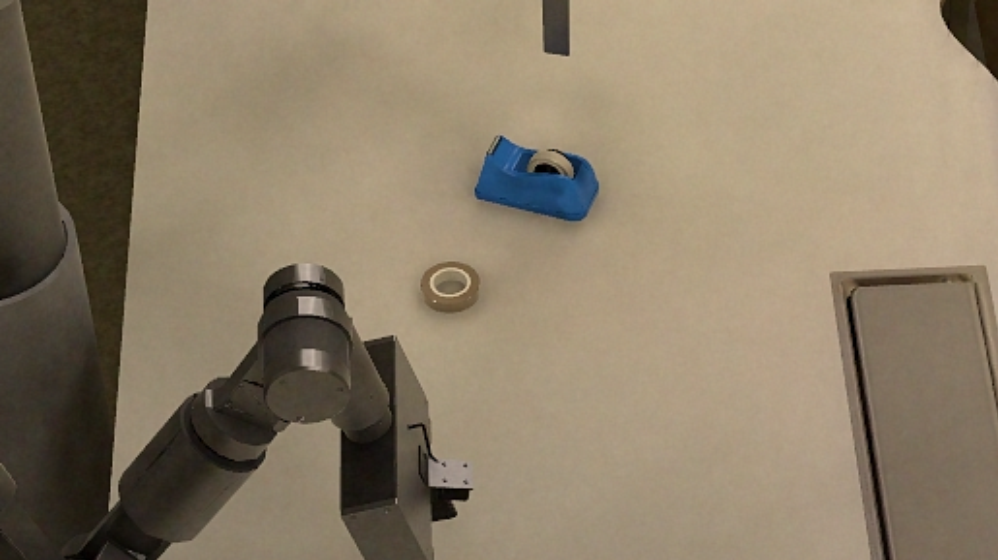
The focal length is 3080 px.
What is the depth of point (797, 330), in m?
2.68
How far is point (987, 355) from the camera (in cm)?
266.4
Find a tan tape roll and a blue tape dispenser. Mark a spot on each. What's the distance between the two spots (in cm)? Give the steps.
Tan tape roll: at (429, 285), depth ≈ 270.4 cm
Blue tape dispenser: at (520, 190), depth ≈ 277.3 cm
Gap across the image ≈ 11.7 cm
Depth gap = 277.3 - 270.4 = 6.9 cm
Total distance = sqrt(gap across the image^2 + depth gap^2) = sqrt(11.7^2 + 6.9^2) = 13.6 cm
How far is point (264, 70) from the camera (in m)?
2.92
